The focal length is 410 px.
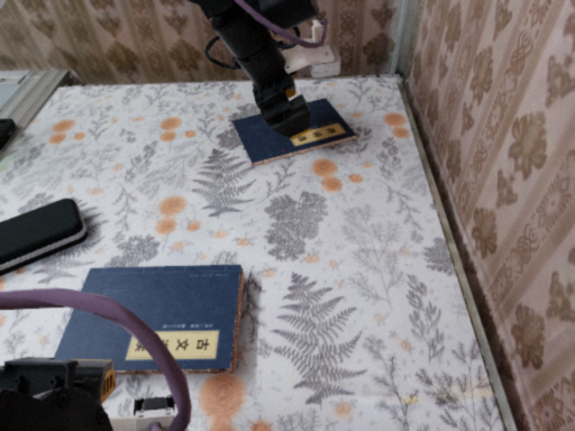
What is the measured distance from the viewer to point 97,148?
706mm

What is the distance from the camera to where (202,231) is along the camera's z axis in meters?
0.563

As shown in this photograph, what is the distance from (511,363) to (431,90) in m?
0.462

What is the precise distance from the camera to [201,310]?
0.449 m

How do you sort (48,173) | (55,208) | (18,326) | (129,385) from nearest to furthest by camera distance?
(129,385), (18,326), (55,208), (48,173)

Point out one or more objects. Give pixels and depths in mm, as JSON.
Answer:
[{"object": "black glasses case", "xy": [17, 234], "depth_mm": 532}]

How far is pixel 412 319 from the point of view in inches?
18.03

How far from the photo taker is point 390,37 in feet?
2.817

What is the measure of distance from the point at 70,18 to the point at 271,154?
55.7 centimetres

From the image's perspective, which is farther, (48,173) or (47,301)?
(48,173)

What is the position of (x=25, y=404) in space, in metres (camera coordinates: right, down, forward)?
(-0.087, 0.063, 0.134)

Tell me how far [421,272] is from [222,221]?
27.4 centimetres

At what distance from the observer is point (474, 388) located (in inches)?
15.90

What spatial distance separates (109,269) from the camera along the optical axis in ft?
1.616

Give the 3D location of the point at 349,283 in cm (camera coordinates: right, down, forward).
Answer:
(7.6, 8.3, 49.4)

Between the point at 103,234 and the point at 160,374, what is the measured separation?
234 millimetres

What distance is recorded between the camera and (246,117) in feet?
2.412

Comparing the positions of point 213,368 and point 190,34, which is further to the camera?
point 190,34
